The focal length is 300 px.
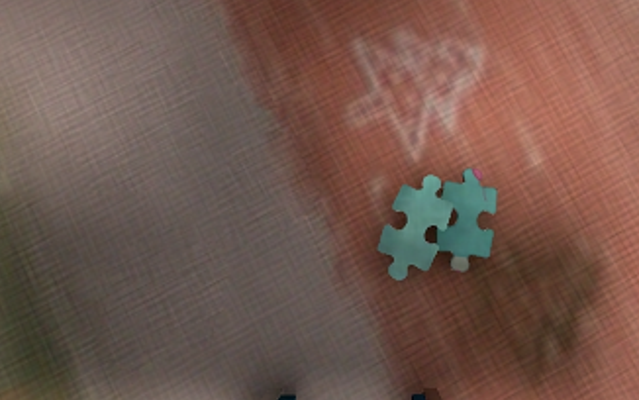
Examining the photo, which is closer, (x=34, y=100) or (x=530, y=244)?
(x=530, y=244)

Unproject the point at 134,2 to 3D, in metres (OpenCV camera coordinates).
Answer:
(-0.052, -0.059, 0.101)

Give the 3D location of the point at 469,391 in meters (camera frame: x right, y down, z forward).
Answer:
(0.042, 0.052, 0.078)

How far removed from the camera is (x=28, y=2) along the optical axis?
10.8 centimetres

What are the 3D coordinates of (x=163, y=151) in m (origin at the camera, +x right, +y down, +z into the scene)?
(-0.042, -0.014, 0.098)

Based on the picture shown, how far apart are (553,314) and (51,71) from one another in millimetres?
160

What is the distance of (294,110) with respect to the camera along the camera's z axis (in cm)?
9.1

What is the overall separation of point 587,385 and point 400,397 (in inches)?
2.02

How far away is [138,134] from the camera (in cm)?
9.9

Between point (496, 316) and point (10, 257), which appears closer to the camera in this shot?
point (496, 316)

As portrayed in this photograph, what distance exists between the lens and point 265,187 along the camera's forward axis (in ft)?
0.300

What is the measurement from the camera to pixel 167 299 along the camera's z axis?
3.76 inches

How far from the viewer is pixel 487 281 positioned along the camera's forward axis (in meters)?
0.078

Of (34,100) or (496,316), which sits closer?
(496,316)

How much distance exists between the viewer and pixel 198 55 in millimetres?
97

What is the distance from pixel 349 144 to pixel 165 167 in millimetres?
53

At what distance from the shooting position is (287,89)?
0.091m

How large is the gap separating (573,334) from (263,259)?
3.50 inches

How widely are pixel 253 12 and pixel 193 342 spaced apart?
96mm

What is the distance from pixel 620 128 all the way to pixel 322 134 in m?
0.087

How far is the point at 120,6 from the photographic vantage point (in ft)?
0.335
